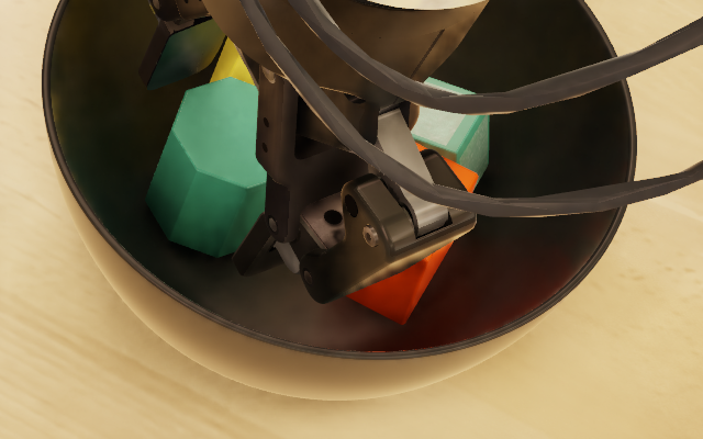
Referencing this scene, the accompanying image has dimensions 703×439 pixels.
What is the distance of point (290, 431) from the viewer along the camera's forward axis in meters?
0.736

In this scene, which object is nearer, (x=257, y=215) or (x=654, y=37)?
(x=257, y=215)

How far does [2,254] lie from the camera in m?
0.752

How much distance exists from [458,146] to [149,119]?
9.7 centimetres

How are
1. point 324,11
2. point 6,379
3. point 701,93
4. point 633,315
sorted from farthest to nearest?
point 701,93 → point 633,315 → point 6,379 → point 324,11

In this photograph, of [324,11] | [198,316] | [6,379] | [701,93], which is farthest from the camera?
[701,93]

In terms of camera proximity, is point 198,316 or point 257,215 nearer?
point 198,316

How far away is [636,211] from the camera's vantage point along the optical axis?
0.802 meters

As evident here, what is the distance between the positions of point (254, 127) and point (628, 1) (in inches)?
6.63

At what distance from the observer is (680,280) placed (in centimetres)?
79.0

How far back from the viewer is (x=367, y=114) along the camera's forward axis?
2.071ft

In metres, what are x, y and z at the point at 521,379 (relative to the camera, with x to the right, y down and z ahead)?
(0.050, 0.047, 0.760)

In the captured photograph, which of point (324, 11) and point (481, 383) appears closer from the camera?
point (324, 11)

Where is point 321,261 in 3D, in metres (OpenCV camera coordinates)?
(-0.008, 0.011, 0.670)

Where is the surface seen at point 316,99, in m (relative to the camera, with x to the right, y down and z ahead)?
(-0.008, -0.027, 0.572)

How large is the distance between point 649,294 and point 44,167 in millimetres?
188

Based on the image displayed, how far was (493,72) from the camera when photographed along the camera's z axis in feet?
2.585

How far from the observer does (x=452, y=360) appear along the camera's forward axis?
0.691 metres

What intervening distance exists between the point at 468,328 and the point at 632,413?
5.6 centimetres

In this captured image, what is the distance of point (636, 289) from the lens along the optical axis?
785 millimetres

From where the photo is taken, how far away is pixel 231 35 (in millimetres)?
615

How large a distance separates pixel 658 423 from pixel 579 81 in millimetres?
251

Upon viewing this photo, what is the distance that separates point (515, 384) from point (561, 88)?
0.786 ft
